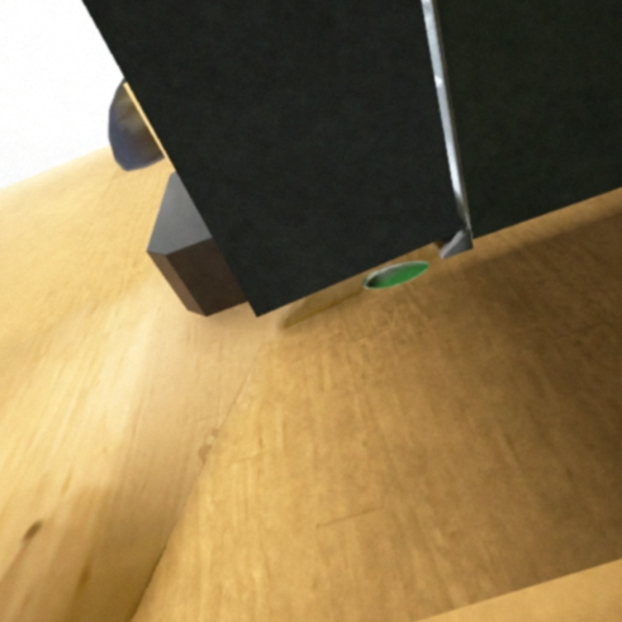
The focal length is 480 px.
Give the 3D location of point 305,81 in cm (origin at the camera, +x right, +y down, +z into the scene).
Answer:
(-0.9, -40.9, 83.0)

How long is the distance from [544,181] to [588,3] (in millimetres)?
353

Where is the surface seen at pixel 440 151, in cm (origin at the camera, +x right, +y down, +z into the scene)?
(26.6, -33.4, 96.3)

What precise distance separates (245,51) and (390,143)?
0.322 meters

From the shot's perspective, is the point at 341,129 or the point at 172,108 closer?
the point at 172,108

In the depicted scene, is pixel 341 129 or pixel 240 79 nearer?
pixel 240 79

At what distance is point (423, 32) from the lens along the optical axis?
822 mm

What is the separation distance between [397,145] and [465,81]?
17.8 cm

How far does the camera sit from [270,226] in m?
0.980

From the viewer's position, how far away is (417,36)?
823mm

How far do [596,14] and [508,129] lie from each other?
245 millimetres

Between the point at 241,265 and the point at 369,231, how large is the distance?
0.937 feet

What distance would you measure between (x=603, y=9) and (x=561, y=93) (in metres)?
0.153

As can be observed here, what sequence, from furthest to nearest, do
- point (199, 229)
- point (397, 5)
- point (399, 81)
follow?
point (199, 229) → point (399, 81) → point (397, 5)

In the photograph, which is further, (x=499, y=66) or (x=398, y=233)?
(x=398, y=233)

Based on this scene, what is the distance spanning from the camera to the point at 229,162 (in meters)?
0.886

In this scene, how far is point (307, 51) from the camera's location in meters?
0.801

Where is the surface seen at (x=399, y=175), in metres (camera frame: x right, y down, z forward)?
(0.184, -0.286, 0.975)

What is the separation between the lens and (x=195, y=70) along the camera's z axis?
2.572 ft

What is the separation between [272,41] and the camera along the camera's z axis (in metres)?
0.782

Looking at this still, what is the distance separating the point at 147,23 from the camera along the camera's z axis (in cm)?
73.2

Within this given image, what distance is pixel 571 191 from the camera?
1.090 metres

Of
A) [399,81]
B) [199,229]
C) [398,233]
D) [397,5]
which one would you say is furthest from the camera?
[199,229]
